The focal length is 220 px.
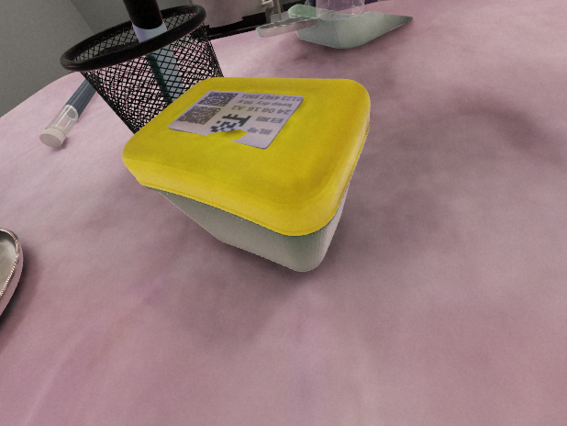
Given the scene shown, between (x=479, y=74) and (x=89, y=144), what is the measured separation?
426 millimetres

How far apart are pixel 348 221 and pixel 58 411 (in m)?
0.18

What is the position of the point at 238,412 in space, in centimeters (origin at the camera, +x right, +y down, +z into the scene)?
(-1.9, 8.5, 9.2)

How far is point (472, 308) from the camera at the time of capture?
99 millimetres

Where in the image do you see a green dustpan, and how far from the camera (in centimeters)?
(363, 29), 27.0 centimeters

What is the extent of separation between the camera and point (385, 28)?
0.935 ft

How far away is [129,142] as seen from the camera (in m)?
0.08

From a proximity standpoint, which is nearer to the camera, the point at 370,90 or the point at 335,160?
the point at 335,160

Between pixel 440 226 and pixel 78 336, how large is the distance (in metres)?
0.22

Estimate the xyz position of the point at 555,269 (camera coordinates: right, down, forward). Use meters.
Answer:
(0.126, 0.026, 0.102)

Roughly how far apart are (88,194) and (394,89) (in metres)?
0.31

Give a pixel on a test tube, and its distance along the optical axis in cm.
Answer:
(61, 125), 27.6 cm

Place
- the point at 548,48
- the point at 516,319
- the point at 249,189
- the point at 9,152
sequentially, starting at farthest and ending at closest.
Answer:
the point at 9,152 → the point at 548,48 → the point at 516,319 → the point at 249,189

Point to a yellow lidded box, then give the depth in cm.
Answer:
(252, 237), 9.3 cm

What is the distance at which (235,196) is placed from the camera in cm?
6.0

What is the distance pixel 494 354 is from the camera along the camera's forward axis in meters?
0.09

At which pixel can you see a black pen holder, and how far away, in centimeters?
(160, 39), 10.6 centimeters

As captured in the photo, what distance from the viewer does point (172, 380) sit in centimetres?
10.3

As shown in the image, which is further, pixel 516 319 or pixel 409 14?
pixel 409 14

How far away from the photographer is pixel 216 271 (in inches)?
5.18

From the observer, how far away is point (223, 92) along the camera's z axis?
0.297ft
